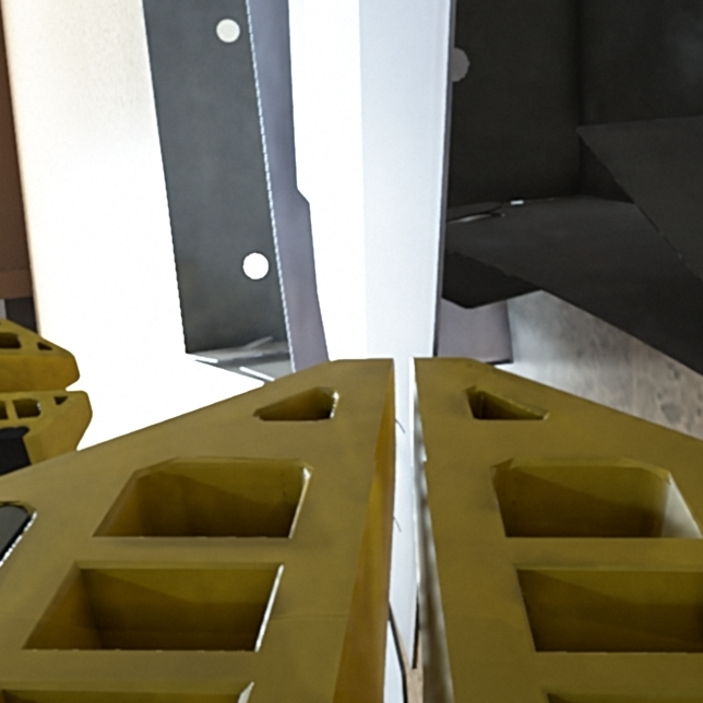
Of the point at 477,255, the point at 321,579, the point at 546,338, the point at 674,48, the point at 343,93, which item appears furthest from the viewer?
the point at 546,338

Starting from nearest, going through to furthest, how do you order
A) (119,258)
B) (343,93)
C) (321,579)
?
(321,579), (343,93), (119,258)

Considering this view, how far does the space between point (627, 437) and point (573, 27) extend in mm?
270

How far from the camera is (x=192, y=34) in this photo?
55.9cm

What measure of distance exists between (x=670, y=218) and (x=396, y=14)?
3.53 inches

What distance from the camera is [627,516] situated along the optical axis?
7.7 cm

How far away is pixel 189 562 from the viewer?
64 mm

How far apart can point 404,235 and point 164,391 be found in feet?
3.583

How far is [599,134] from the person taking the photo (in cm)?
19.9

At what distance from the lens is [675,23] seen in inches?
10.96

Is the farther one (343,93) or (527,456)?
(343,93)

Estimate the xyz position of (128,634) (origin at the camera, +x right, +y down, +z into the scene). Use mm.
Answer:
(-13, 16, 68)

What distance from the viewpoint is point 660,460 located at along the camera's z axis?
0.074 m

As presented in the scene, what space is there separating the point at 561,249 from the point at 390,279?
5.32 inches

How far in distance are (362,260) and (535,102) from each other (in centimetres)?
22.3

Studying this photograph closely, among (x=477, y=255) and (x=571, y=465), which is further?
(x=477, y=255)

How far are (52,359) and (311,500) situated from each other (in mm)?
434

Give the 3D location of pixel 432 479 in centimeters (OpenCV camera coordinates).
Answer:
(0.5, 0.8, 7.2)

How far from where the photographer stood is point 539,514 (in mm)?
78

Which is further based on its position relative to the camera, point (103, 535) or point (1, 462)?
point (1, 462)

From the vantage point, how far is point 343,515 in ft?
0.224

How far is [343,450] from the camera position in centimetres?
7.7

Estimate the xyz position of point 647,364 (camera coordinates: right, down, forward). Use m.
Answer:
(0.081, 0.003, 0.321)
